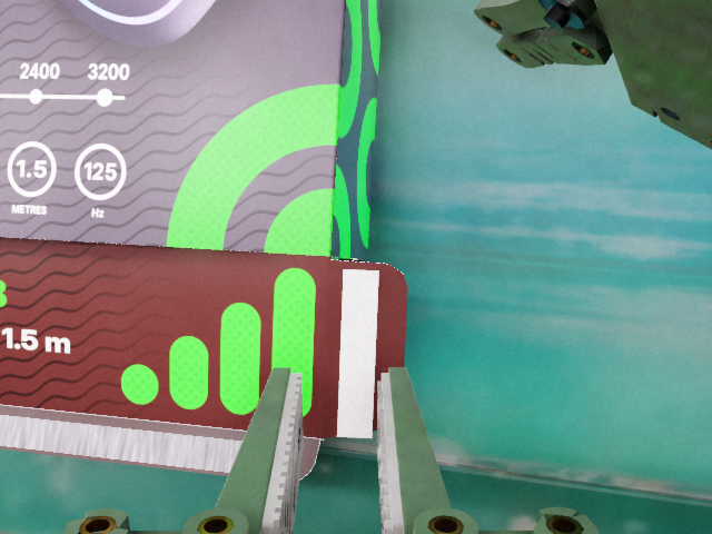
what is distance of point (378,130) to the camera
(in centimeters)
28.5

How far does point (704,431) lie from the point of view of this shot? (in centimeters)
26.2

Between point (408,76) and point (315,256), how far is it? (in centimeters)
8.7

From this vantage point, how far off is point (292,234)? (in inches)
9.1

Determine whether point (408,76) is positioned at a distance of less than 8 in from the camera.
no

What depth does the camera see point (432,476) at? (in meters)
0.161

